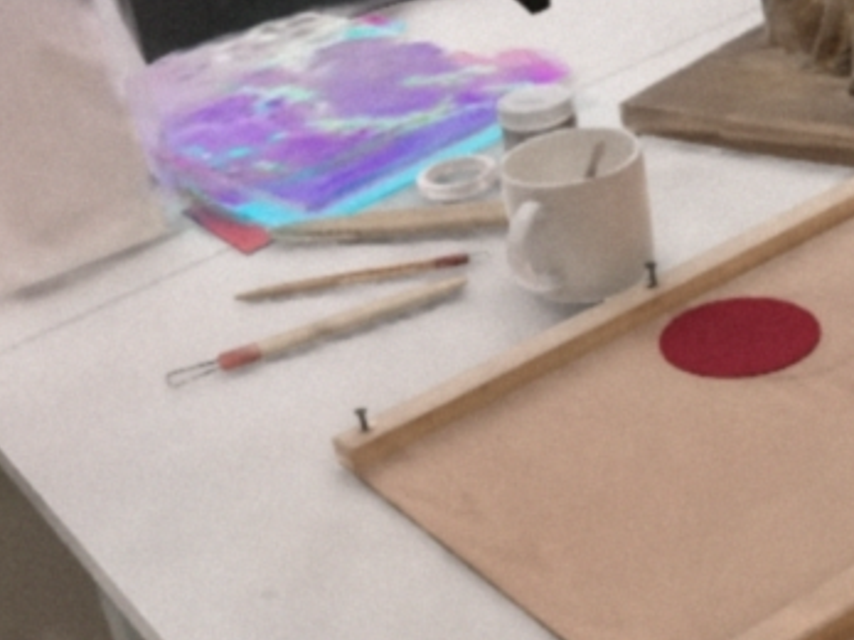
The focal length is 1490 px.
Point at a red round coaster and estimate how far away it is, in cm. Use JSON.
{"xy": [751, 331], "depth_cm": 86.7}
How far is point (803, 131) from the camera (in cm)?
105.2
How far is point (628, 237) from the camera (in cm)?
93.6
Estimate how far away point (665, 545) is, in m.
0.717
